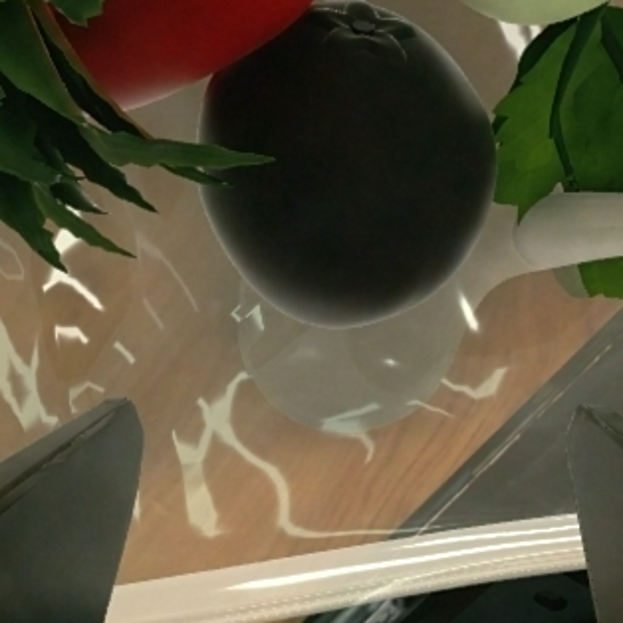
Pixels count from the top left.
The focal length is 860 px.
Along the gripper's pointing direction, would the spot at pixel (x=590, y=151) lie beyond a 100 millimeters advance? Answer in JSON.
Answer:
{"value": false}
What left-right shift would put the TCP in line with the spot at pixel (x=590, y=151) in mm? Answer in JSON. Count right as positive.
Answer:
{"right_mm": 47}
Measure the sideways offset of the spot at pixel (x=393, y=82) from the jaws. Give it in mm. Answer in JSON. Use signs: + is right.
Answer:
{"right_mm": 6}
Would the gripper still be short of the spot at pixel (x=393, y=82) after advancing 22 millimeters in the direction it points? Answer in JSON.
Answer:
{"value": true}
